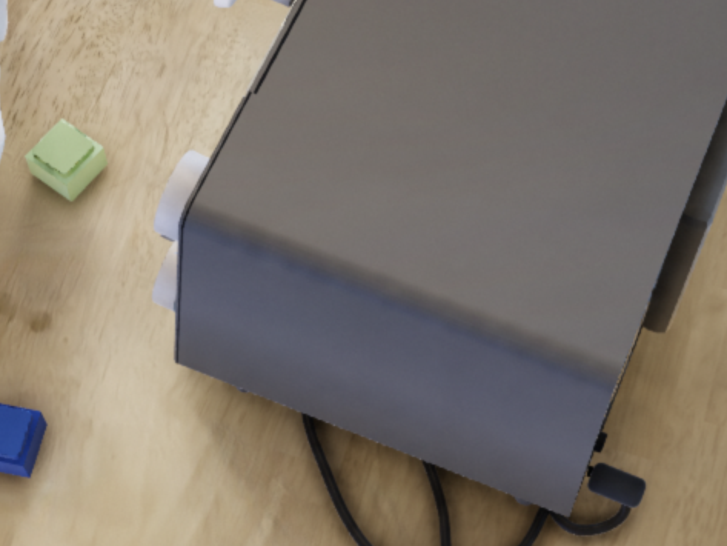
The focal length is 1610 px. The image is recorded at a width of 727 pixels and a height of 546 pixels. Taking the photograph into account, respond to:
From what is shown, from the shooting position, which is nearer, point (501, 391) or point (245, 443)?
point (501, 391)

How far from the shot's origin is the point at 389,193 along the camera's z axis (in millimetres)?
708

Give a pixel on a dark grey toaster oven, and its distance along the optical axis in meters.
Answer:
(434,49), 0.741 meters

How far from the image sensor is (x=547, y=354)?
0.677 meters

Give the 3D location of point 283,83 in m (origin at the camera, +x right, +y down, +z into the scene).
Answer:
(-0.036, -0.086, 0.734)

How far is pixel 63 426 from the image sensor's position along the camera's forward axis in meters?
0.881

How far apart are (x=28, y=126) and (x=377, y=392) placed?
1.011 ft

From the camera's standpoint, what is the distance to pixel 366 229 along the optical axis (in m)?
0.700

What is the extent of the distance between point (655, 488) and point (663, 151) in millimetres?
225

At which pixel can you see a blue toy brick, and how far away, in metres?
(5,439), 0.852 metres

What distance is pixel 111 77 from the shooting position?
980 millimetres

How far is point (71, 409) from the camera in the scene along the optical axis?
885 mm

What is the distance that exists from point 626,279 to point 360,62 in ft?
0.521

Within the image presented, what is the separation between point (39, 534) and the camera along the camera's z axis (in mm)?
854

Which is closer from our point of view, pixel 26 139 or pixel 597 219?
pixel 597 219

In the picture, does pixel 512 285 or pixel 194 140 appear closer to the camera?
pixel 512 285

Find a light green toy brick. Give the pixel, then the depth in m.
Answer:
(79, 162), 0.927 m

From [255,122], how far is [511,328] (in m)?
0.150

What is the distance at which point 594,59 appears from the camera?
0.739 meters

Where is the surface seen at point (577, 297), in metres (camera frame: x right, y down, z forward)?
(0.091, 0.010, 0.685)
